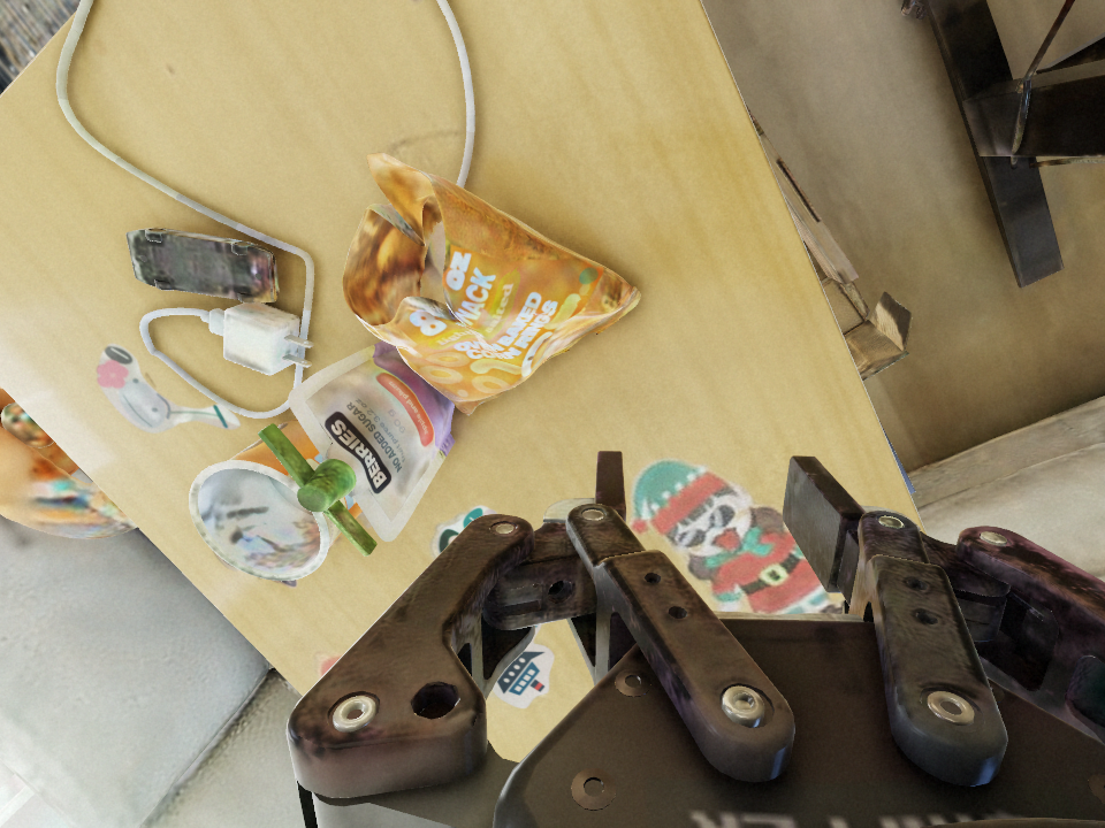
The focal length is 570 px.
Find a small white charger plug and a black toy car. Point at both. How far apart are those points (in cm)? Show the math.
Small white charger plug: pixel (252, 334), depth ≈ 31.6 cm
Black toy car: pixel (206, 262), depth ≈ 30.7 cm
Difference in the image plane ≈ 4.2 cm
Depth difference = 31.6 − 30.7 = 0.9 cm
Distance = √(difference in the image plane² + depth difference²) = √(4.2² + 0.9²) = 4.3 cm
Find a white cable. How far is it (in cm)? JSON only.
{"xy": [75, 36], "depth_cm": 28.4}
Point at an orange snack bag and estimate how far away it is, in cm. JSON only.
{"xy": [470, 308], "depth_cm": 23.3}
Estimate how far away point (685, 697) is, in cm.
7.2
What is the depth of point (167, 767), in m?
1.09
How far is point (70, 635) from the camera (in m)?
1.05
